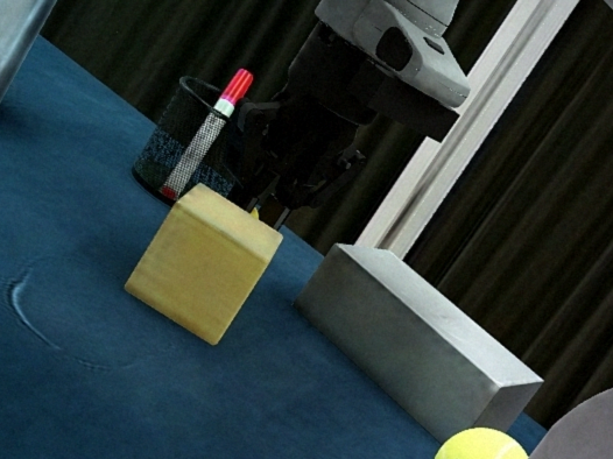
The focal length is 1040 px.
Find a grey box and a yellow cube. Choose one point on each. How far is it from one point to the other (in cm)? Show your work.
Grey box: pixel (345, 306), depth: about 82.0 cm
Yellow cube: pixel (209, 272), depth: about 67.9 cm
Gap across the image: about 9.4 cm
Depth gap = 82.0 - 67.9 = 14.1 cm
Distance = sqrt(gap across the image^2 + depth gap^2) = sqrt(9.4^2 + 14.1^2) = 16.9 cm
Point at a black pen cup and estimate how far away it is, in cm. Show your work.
Pixel: (152, 181)
Edge pixels: (166, 204), (218, 110)
Size in pixels = sqrt((218 - 166)^2 + (204 - 110)^2) = 107 px
Actual size: about 9.3 cm
Distance from the camera = focal length * actual size / size in pixels = 1040 * 9.3 / 107 = 90.4 cm
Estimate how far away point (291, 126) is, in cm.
76.1
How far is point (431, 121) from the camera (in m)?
0.743
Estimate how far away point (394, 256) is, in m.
0.901
